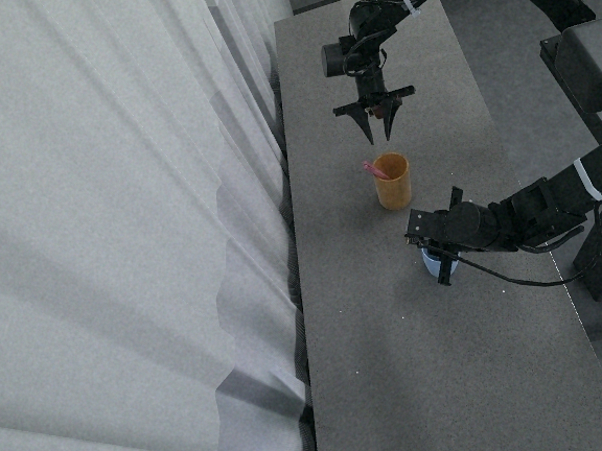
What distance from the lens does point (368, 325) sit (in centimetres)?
101.2

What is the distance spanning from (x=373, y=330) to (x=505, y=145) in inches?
61.73

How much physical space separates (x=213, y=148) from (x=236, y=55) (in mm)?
510

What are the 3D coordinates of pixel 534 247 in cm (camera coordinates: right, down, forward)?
(33.3, 3.2, 66.0)

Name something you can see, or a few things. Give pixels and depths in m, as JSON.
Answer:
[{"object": "brown wooden holder", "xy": [392, 198], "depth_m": 1.091}]

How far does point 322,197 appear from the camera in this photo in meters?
1.215

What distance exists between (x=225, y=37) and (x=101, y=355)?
968 mm

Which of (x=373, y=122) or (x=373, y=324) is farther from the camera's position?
(x=373, y=122)

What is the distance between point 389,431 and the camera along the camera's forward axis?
897 mm

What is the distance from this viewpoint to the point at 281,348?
100.8 cm

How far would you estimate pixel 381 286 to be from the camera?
3.440ft

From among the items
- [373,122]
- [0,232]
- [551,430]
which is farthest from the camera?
[373,122]

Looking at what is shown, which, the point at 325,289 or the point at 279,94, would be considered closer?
the point at 325,289

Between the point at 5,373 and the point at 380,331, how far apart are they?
0.794 m

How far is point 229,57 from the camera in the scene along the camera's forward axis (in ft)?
3.443

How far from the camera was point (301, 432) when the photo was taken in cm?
100.9

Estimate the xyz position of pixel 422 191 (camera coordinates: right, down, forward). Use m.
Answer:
(0.303, -0.085, 1.144)

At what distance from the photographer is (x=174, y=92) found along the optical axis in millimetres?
702
